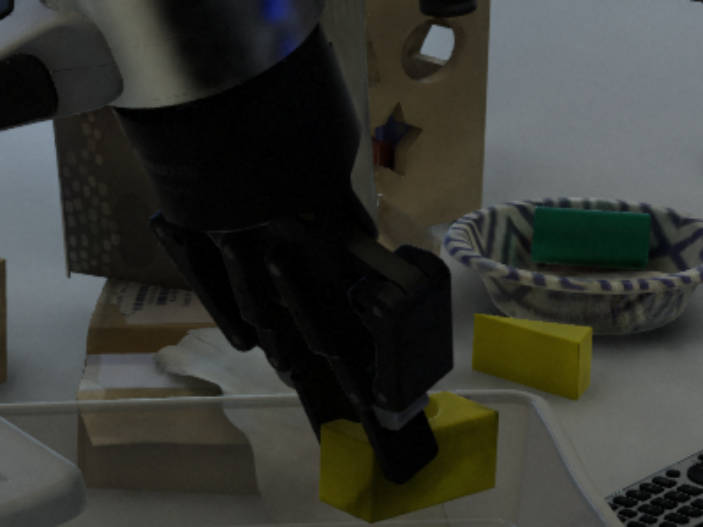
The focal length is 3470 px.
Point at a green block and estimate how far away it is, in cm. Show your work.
Position in the image: (591, 230)
Edges: (532, 234), (649, 241)
Size in pixels = sqrt((649 - 532)^2 + (241 - 234)^2) = 117 px
Physical size ≈ 6.1 cm
Distance = focal length * physical size / size in pixels = 3470 * 6.1 / 117 = 180.9 cm
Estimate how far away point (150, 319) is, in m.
1.600
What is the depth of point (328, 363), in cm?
123.3
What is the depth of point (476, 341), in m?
1.695
